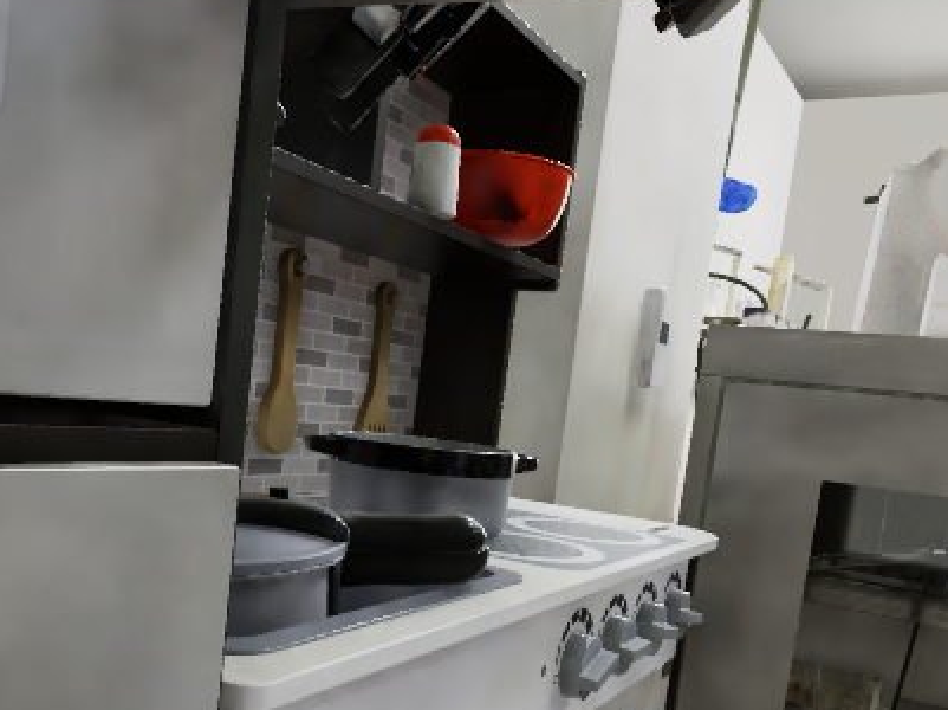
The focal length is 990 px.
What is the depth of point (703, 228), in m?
1.468
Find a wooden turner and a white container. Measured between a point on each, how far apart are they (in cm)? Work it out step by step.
Wooden turner: at (377, 420), depth ~ 86.0 cm
White container: at (431, 195), depth ~ 65.3 cm
Offset in the image plane ~ 13.5 cm
Depth offset = 86.0 - 65.3 = 20.7 cm
Straight-line distance = sqrt(offset in the image plane**2 + depth offset**2) = sqrt(13.5**2 + 20.7**2) = 24.7 cm
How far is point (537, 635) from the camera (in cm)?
53.6
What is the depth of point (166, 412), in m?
0.290
